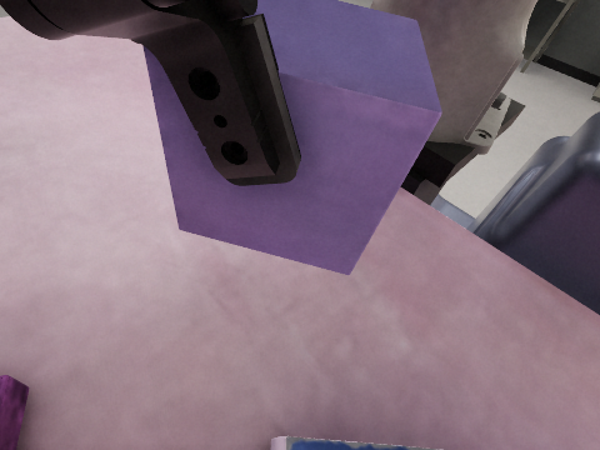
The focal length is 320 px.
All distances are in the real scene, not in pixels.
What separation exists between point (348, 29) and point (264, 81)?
0.047m

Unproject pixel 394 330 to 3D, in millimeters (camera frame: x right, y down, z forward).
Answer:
(57, 64, 193)

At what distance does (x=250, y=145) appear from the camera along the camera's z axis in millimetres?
70

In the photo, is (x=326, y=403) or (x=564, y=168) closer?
(x=326, y=403)

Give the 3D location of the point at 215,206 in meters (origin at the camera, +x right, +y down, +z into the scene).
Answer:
(-0.029, -0.006, 0.107)

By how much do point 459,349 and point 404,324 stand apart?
0.034 meters

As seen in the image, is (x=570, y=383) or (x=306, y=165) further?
(x=570, y=383)

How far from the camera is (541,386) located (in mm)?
187

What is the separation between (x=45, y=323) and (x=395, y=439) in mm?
186

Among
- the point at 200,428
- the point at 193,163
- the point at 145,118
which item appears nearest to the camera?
the point at 193,163

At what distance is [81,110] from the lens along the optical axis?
276 millimetres

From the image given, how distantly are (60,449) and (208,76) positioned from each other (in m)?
0.162

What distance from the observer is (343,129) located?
7.7 cm

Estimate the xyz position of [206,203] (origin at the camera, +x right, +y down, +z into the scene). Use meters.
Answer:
(-0.032, -0.008, 0.106)

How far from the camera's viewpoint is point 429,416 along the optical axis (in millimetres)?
165

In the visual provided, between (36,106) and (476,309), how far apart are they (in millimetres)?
386

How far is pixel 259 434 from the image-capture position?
0.146m

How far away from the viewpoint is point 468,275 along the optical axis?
232 mm

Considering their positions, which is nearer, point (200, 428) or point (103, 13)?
point (103, 13)

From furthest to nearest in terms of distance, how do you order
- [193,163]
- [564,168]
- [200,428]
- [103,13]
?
[564,168] > [200,428] > [193,163] > [103,13]

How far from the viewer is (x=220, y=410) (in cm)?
14.9

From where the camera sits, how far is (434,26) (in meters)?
0.246

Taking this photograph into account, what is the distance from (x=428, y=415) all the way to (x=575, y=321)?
0.139 m
